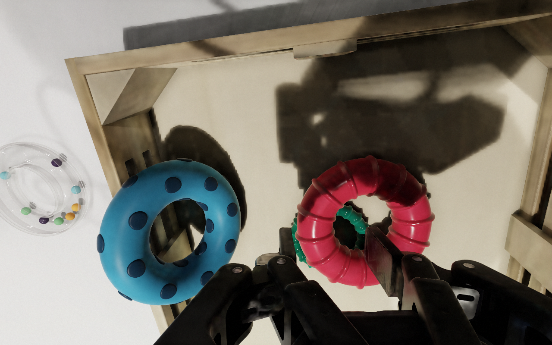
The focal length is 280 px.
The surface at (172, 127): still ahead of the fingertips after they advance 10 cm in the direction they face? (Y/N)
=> N
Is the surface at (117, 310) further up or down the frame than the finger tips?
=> down
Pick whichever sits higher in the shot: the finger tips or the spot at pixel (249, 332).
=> the finger tips
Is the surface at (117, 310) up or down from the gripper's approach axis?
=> down
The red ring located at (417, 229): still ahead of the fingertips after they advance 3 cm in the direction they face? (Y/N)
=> N
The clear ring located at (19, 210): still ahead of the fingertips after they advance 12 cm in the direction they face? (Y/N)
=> N
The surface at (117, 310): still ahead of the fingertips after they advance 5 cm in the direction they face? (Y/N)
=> Y
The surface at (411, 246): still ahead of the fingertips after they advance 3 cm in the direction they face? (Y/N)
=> N
